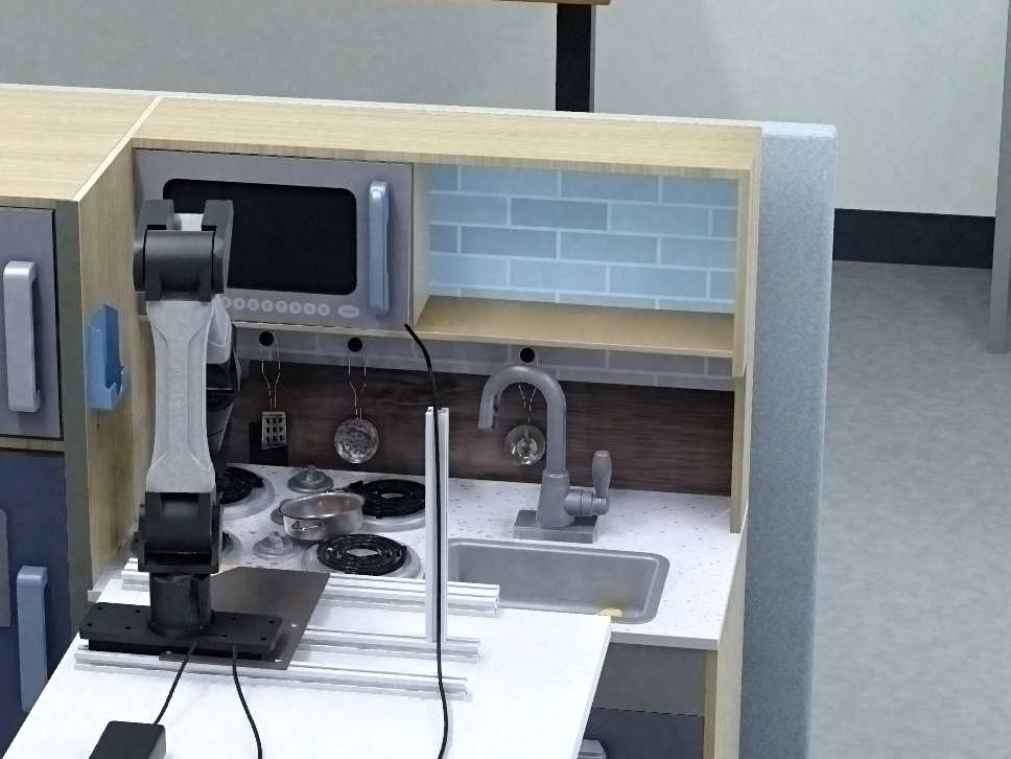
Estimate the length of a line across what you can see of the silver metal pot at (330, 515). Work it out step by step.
Physical size ≈ 9.0 cm
Opposite edges: (284, 524), (361, 507)
Apparent size = √((361 - 284)² + (524 - 507)²) = 79 px
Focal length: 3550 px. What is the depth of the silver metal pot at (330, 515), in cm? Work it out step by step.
Distance = focal length × physical size / apparent size = 3550 × 9.0 / 79 = 404.4 cm
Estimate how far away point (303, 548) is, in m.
3.994
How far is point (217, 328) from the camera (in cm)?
368.8
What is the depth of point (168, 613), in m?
3.562
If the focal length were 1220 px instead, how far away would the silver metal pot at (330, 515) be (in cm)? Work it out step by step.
Distance = focal length × physical size / apparent size = 1220 × 9.0 / 79 = 139.0 cm
